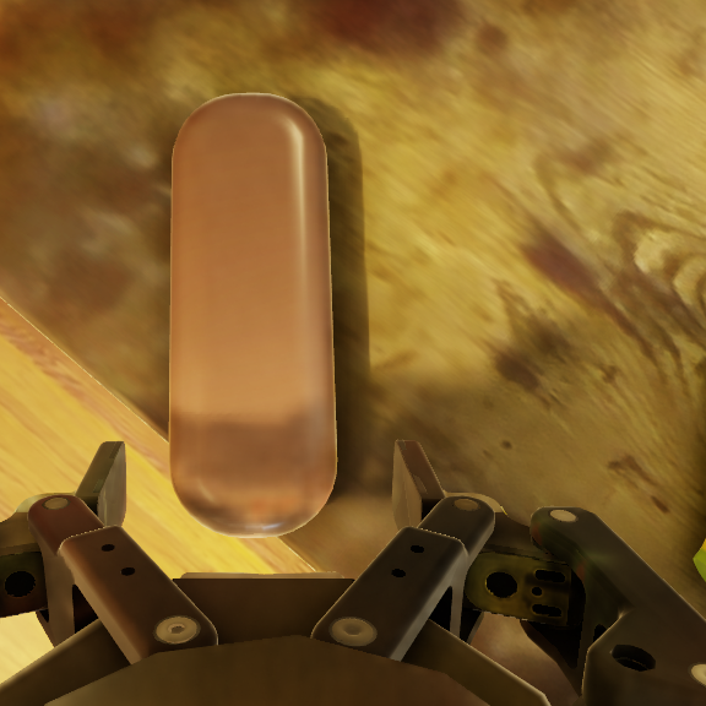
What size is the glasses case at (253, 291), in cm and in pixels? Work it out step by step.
Real span ≈ 13.5 cm
Edge pixels: (253, 93), (253, 538)
Apparent span = 538 − 93 = 445 px
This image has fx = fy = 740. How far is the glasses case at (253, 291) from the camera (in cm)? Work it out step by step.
Depth = focal length × real span / apparent span = 740 × 13.5 / 445 = 22.4 cm
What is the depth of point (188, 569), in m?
0.969
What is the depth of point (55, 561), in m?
0.138
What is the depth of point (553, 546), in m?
0.142
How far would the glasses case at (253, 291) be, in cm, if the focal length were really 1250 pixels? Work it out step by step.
Depth = focal length × real span / apparent span = 1250 × 13.5 / 445 = 37.9 cm
